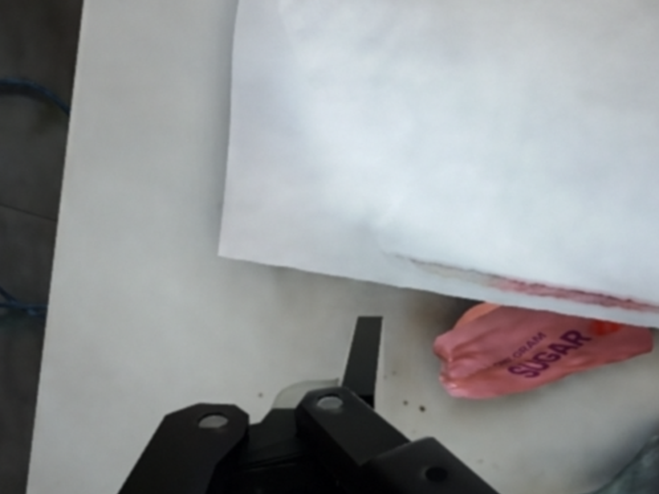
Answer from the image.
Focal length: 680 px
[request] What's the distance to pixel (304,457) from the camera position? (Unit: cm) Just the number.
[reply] 11
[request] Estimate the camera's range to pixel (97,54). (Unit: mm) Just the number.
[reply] 159
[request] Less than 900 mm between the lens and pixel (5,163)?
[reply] no
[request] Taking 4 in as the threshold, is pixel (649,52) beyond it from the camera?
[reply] yes
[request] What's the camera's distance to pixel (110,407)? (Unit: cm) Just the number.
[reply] 20
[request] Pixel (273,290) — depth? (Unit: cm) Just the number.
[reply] 18
